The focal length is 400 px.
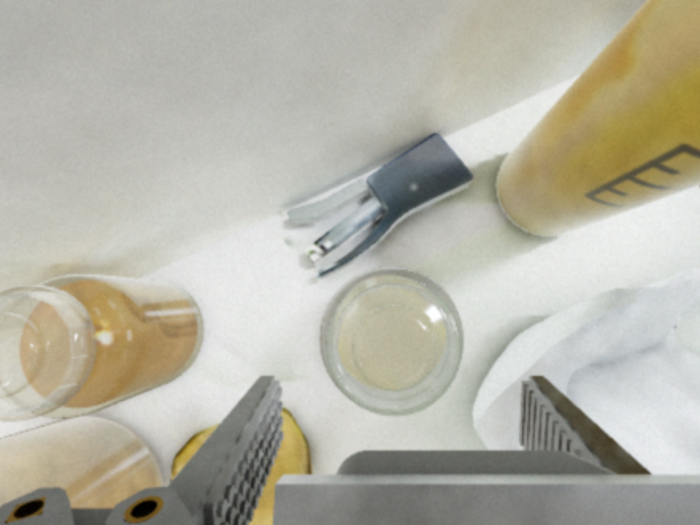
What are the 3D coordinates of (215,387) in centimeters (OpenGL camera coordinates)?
(-10.1, -9.4, -31.4)

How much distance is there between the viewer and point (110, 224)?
0.215 meters

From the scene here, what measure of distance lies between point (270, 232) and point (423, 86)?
6.54 inches

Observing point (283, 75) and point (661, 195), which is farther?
point (661, 195)

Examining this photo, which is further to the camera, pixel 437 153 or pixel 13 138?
pixel 437 153

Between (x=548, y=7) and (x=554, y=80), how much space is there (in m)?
0.129

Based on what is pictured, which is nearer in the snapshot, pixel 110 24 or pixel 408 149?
pixel 110 24

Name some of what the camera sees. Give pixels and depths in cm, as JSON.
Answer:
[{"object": "stapler", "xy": [413, 180], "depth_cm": 29.3}]

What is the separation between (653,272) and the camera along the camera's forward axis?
29.6cm

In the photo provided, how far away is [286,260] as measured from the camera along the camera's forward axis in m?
0.319

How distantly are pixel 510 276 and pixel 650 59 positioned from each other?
195 mm

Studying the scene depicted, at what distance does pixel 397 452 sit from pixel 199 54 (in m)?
0.133

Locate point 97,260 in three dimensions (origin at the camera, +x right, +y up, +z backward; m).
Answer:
(-0.152, 0.002, -0.255)

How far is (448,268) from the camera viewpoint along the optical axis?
0.309m

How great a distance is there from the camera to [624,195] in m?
0.187

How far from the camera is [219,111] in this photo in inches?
6.32

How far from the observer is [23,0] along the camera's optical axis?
9.2cm

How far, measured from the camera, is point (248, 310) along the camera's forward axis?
0.318 meters
